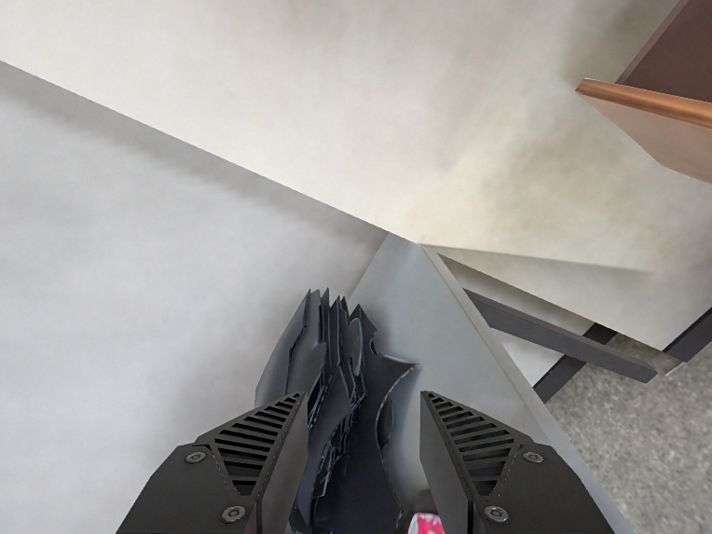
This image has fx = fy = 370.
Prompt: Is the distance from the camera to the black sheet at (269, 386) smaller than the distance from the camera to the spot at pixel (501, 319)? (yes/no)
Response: yes

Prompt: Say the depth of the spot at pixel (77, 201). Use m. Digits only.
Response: 0.533

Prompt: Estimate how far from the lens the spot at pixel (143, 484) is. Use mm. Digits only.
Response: 854

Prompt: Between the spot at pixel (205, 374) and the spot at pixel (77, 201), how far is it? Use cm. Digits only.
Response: 36.7

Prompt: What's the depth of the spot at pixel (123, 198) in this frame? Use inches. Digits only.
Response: 21.3

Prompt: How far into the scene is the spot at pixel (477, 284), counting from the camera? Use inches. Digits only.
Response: 28.6

